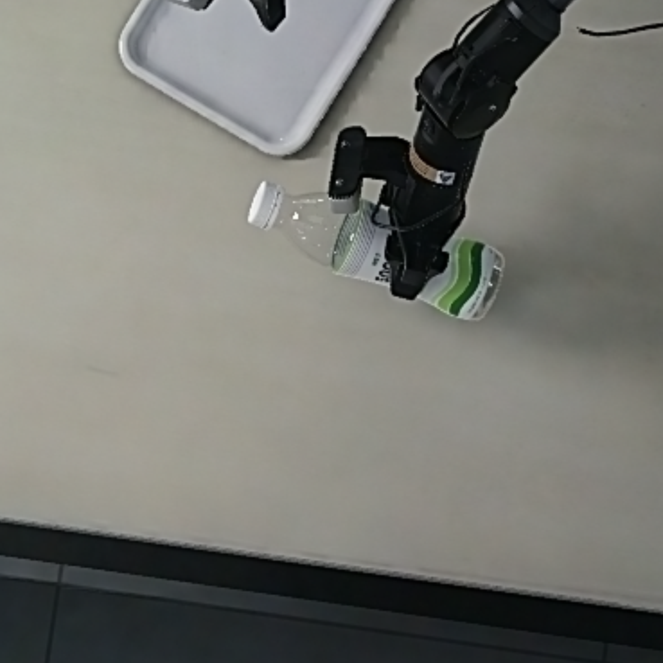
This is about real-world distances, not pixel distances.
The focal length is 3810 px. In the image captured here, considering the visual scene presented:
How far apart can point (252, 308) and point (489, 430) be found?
24.1 centimetres

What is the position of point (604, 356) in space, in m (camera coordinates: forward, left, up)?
(3.438, -0.246, -0.023)

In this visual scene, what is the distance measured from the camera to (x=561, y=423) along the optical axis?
3.428 meters

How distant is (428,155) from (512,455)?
33.1 cm

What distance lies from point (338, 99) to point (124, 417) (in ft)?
1.147

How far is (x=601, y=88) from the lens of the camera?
3473mm

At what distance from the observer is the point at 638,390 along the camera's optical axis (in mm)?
3434

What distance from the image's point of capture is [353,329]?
11.277ft

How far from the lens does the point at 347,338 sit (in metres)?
3.436

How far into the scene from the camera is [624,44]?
3.480m

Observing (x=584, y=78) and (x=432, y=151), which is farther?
(x=584, y=78)

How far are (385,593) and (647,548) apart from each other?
775 mm

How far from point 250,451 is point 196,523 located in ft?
0.265

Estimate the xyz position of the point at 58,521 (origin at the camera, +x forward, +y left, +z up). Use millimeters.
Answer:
(3407, 245, -171)

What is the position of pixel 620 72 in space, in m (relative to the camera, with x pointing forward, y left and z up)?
(3.476, -0.263, 0.236)

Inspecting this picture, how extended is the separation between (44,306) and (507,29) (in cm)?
54.3

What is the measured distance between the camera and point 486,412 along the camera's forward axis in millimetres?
3429

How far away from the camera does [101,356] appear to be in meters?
3.429

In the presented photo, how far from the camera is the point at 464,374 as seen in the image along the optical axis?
3.433m
